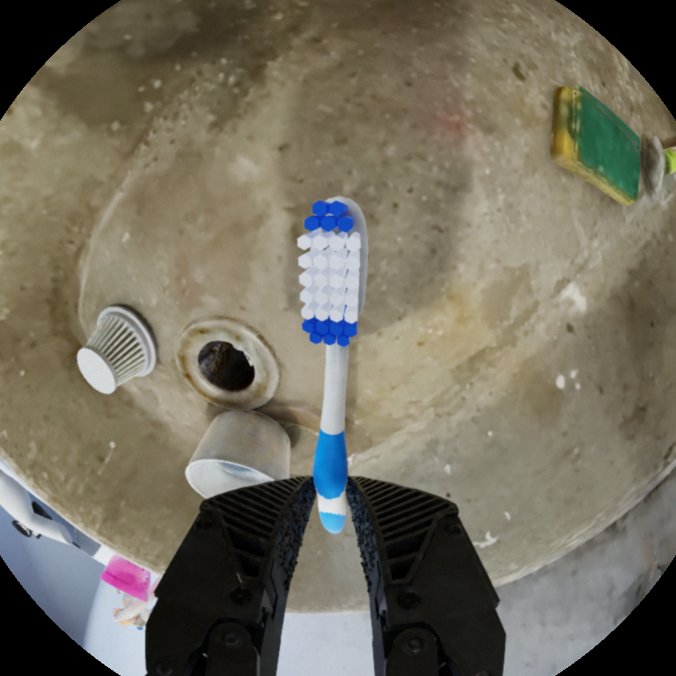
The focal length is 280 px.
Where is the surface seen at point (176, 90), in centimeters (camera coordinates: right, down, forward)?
(-9.1, -14.0, 9.2)

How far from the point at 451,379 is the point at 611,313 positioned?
14.9 cm

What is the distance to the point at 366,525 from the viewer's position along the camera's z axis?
0.068 metres

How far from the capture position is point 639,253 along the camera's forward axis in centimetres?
12.4

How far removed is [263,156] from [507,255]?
0.514 ft

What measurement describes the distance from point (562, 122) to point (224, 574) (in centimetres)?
24.9

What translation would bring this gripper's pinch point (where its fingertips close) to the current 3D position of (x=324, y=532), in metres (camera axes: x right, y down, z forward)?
(-0.011, 0.142, 0.128)

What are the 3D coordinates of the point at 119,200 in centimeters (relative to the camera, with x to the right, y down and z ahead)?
(-14.1, -8.9, 12.3)

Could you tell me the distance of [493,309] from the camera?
0.166 m

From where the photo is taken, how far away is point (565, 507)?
0.130 meters

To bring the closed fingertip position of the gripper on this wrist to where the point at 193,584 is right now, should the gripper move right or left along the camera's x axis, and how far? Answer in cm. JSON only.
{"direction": "left", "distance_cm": 2.8}

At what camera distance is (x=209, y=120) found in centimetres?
10.9

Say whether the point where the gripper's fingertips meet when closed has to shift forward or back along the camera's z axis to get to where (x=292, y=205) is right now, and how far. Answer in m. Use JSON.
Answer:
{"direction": "forward", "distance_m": 0.029}

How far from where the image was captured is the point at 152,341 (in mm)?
172

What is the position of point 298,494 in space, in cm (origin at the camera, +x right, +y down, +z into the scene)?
(-1.3, 5.0, 7.8)

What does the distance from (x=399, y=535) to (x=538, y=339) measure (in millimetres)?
185

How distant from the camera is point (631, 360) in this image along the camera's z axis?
0.409 feet

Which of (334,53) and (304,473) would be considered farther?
(304,473)

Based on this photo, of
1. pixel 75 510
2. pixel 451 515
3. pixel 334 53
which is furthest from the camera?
pixel 75 510

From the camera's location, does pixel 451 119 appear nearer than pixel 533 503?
Yes

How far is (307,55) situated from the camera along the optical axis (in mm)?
92

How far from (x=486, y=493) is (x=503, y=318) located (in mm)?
136

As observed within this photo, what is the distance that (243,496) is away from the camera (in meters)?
0.073

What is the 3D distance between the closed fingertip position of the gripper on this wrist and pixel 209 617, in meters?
0.081

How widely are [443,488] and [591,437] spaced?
128mm

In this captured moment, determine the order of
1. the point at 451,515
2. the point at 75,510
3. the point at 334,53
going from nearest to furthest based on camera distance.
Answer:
the point at 451,515, the point at 334,53, the point at 75,510
